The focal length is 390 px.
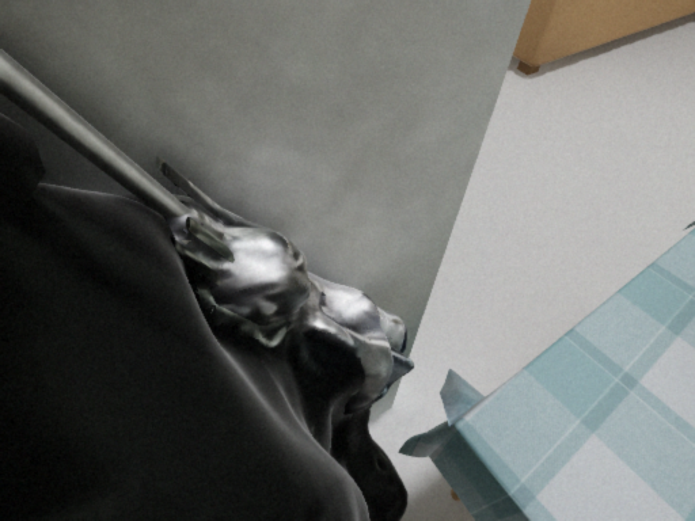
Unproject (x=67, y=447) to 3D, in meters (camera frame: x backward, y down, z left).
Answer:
(-0.066, 0.032, 0.048)

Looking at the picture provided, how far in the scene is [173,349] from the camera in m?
0.095

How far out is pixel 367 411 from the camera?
0.314 m

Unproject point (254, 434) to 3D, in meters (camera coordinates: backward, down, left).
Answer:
(-0.097, 0.044, 0.023)

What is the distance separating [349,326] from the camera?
20.8 centimetres

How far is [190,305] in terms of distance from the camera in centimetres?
11.4

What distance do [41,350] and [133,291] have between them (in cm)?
2.5

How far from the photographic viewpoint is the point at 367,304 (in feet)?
0.720

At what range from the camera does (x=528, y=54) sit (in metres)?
1.463

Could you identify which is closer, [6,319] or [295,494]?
[6,319]

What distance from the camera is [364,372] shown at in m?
0.215

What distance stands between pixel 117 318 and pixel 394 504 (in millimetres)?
280

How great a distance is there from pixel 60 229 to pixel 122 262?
0.053 feet

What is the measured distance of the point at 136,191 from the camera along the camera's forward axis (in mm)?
128

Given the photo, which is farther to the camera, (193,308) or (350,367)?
(350,367)

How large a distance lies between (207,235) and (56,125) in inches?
2.18

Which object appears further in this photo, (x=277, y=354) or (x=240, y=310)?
(x=277, y=354)
